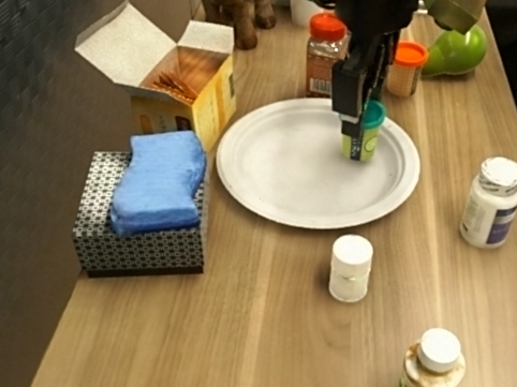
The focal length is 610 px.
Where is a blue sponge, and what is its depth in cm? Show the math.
Pixel: (168, 204)
Edge pixels: (114, 187), (202, 179)
Size in pixels = sqrt((202 - 114)**2 + (187 - 179)**2) = 88 px
Real size ~ 7.7 cm
Depth = focal length * real size / size in pixels = 610 * 7.7 / 88 = 53.4 cm
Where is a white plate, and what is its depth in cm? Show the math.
Pixel: (275, 177)
Edge pixels: (216, 163), (419, 163)
Size in pixels = 419 - 216 = 203 px
Real size ~ 21.5 cm
Depth = focal length * real size / size in pixels = 610 * 21.5 / 203 = 64.6 cm
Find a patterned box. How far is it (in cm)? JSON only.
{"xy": [98, 190], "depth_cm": 55.2}
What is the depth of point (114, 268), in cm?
54.2
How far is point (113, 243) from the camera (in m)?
0.521
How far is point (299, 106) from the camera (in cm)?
73.3
